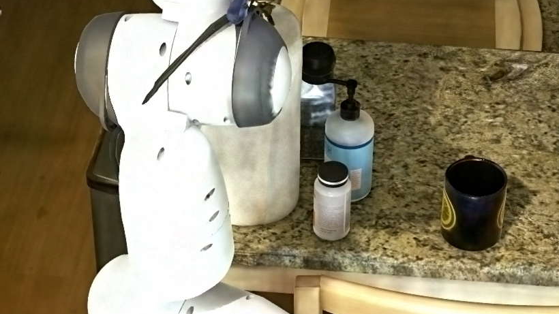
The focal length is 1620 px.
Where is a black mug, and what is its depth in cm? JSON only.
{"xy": [470, 214], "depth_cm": 213.7}
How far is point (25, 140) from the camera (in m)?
3.864
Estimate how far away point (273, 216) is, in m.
2.209
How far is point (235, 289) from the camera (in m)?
1.785
